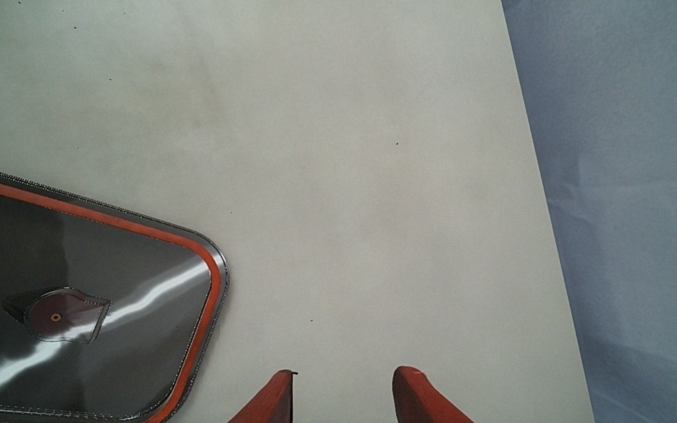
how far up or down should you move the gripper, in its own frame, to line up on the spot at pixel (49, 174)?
Up: 9.4cm.
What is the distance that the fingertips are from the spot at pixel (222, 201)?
16.6cm.
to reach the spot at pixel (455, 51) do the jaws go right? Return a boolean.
True
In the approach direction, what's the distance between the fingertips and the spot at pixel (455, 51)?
19.1cm.
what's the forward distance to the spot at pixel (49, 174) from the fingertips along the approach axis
7.8cm.
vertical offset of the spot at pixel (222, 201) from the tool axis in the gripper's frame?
Up: 7.5cm.
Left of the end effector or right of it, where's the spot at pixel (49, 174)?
Left.
